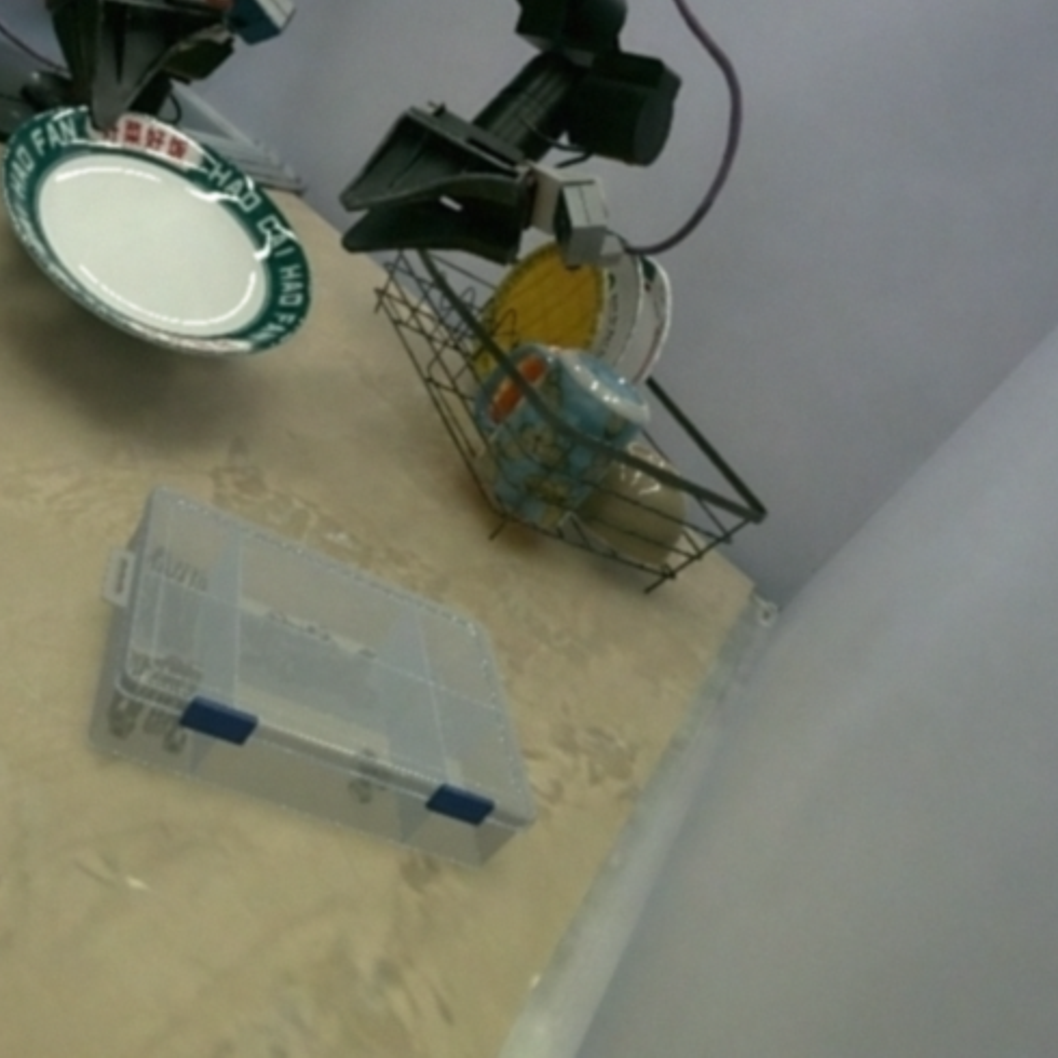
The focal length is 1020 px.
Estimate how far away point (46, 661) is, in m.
0.425
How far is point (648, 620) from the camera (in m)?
0.822
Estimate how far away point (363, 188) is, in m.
0.689
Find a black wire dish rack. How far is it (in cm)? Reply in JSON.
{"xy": [486, 342], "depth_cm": 78.7}
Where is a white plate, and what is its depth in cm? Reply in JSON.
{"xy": [145, 206], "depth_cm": 65.2}
